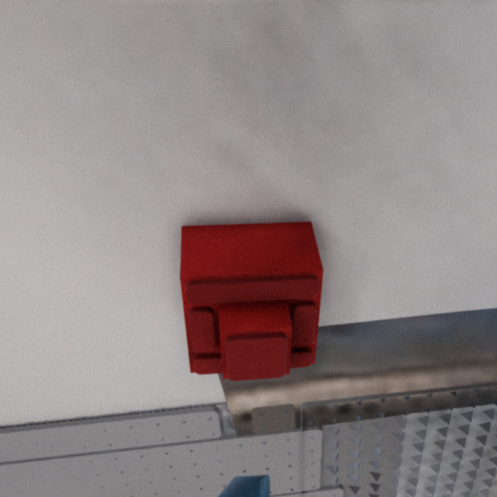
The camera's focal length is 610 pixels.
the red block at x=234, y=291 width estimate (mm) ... 32
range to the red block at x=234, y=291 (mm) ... 136
